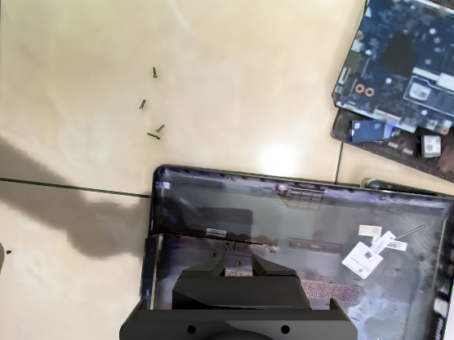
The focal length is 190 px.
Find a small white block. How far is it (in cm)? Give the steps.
Pixel: (428, 149)
Opposite edges: (428, 134), (428, 157)
Apparent span = 157 − 134 = 23 px
Real span ≈ 2.6 cm
Depth = focal length × real span ÷ apparent span = 190 × 2.6 ÷ 23 = 21.5 cm
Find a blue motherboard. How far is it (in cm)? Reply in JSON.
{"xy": [416, 86], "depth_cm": 20.3}
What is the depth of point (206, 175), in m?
0.210
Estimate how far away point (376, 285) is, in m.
0.218
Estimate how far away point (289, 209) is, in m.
0.216
